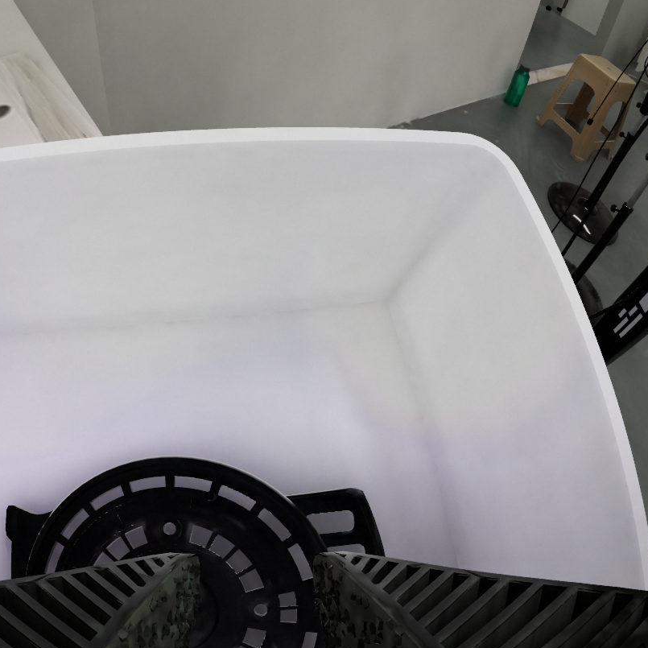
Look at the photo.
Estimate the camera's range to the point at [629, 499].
12.0 cm.
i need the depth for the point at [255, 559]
14.7 cm.
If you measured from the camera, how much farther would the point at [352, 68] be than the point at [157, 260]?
137.5 cm.
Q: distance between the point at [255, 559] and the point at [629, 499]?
12.3 cm.
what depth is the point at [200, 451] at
18.4 cm.
